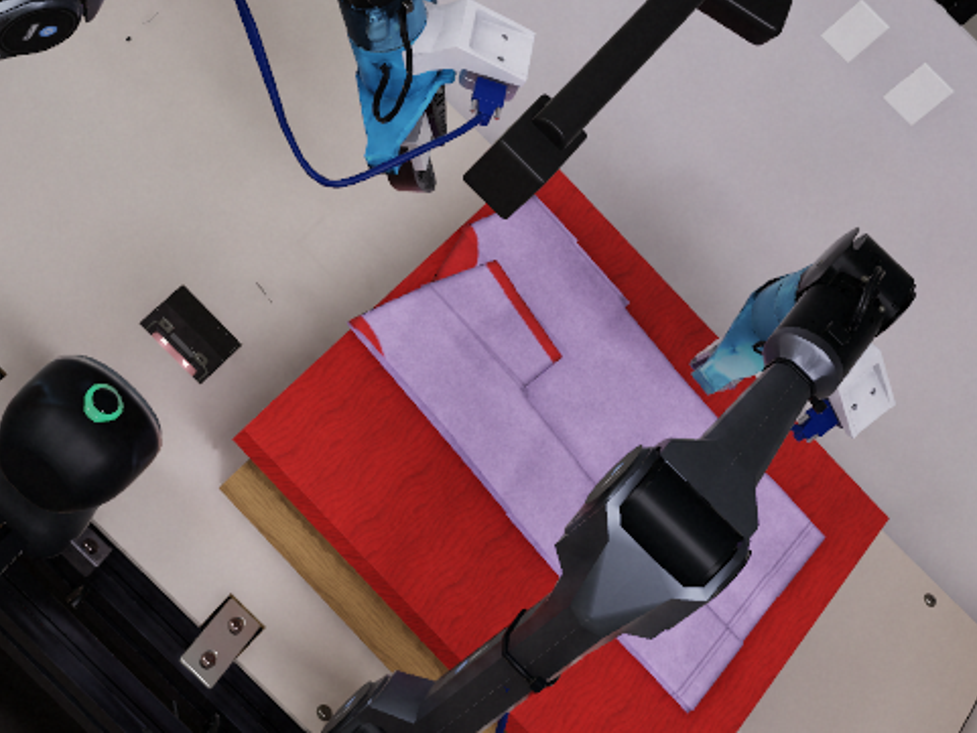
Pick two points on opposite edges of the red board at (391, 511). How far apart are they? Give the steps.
True span ≈ 15.5 cm
Edges: (308, 584), (457, 454)
Span in the image = √((457 − 308)² + (584 − 454)²) = 198 px
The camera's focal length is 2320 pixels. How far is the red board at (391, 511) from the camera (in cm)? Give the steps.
Depth = focal length × true span / span in the image = 2320 × 15.5 / 198 = 181.6 cm
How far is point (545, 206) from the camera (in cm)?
199.2
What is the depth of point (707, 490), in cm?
148.6
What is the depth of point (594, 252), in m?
2.004
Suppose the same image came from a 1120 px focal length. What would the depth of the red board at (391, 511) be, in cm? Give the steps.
Depth = focal length × true span / span in the image = 1120 × 15.5 / 198 = 87.7 cm
